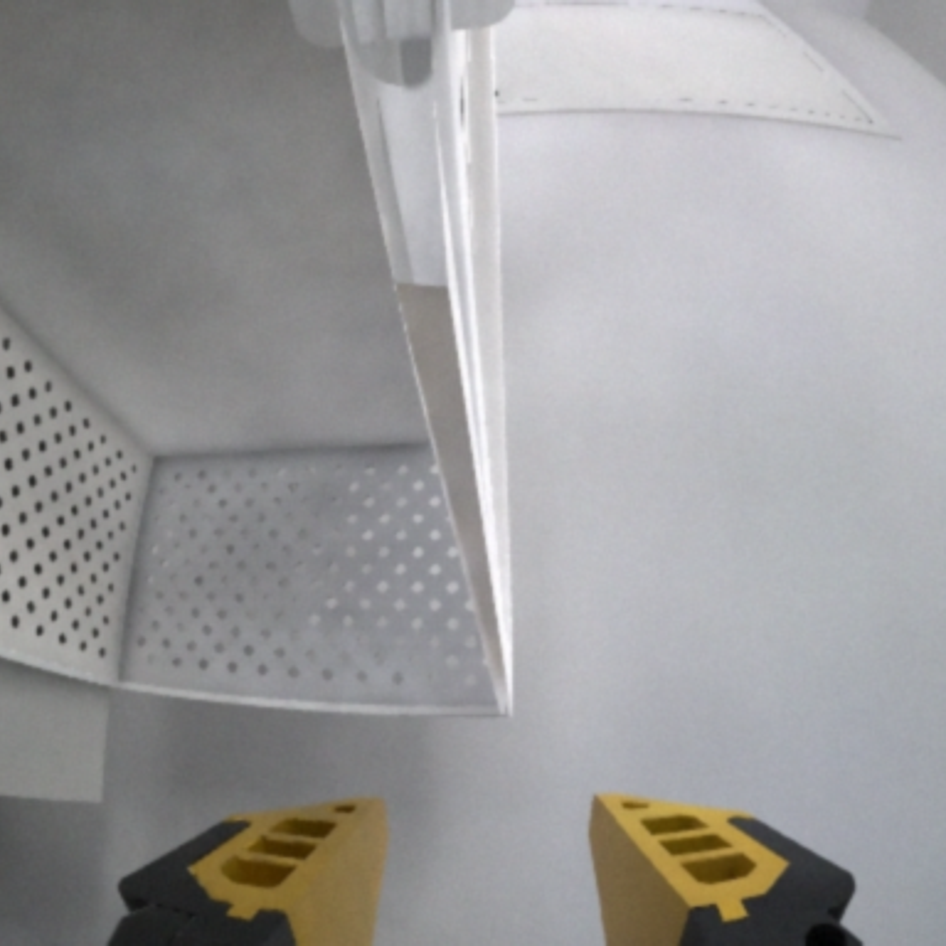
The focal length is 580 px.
In the gripper's forward direction, the gap from the tips to the white perforated basket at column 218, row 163 measures 11.1 centimetres.
Relative to my fingers, point column 415, row 439 is on my left.
Using the gripper's own axes, the move from the fingertips to point column 220, row 114 is 10.6 centimetres to the left, 21.2 centimetres up and 9.0 centimetres forward.
The remaining forward travel before the fingers are even with point column 415, row 439 is 32.9 centimetres.
To aim the arm at the white perforated basket, jog it 11.5 centimetres to the left and 20.0 centimetres up.
